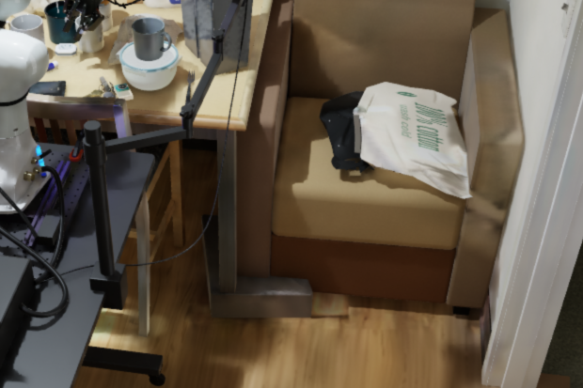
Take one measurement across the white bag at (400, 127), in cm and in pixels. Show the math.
Physical span ≈ 35.5 cm
Edge pixels: (353, 111), (466, 151)
Span in the image = sqrt((466 - 353)^2 + (151 - 111)^2) = 120 px
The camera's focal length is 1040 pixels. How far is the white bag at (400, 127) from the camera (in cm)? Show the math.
Distance from the camera = focal length * physical span / span in the image = 1040 * 35.5 / 120 = 307.7 cm
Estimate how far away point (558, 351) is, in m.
3.181
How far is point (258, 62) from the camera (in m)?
2.980
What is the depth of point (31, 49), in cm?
220.9
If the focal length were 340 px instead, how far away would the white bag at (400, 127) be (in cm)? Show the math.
Distance from the camera = focal length * physical span / span in the image = 340 * 35.5 / 120 = 100.6 cm
